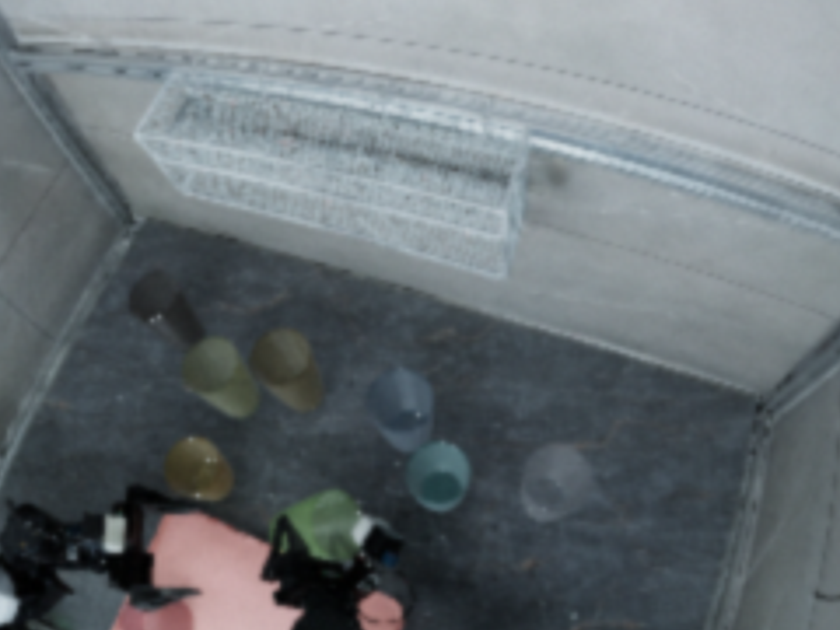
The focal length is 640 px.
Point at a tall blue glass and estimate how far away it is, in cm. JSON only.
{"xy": [411, 393], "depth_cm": 86.2}
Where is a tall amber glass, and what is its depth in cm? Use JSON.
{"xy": [292, 348], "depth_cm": 89.7}
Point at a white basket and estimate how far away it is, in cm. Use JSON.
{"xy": [194, 96], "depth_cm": 73.3}
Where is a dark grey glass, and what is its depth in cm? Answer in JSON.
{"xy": [152, 306], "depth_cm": 96.9}
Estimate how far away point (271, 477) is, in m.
0.906
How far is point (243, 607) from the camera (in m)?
0.823
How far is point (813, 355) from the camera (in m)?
0.716
